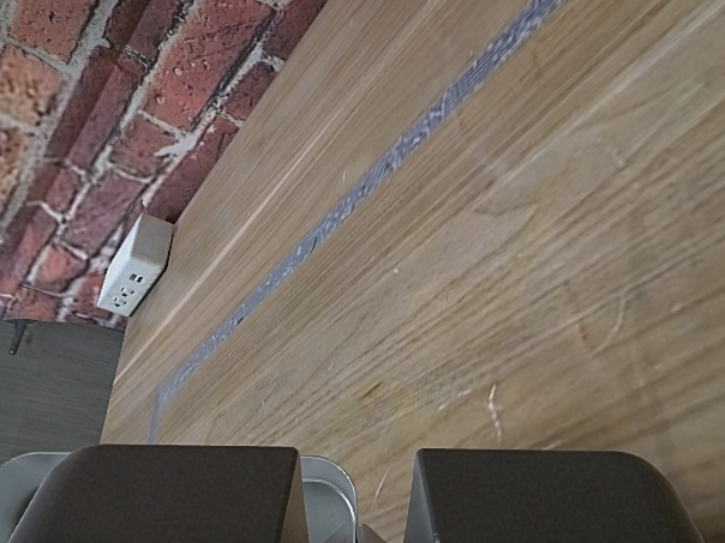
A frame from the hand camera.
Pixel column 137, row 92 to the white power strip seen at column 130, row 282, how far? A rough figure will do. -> 24 centimeters
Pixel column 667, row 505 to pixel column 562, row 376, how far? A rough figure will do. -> 18 centimeters
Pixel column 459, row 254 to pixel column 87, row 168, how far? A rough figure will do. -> 62 centimeters
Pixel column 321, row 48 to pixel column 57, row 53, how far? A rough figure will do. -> 29 centimeters
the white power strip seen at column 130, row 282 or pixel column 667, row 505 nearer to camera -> Pixel column 667, row 505
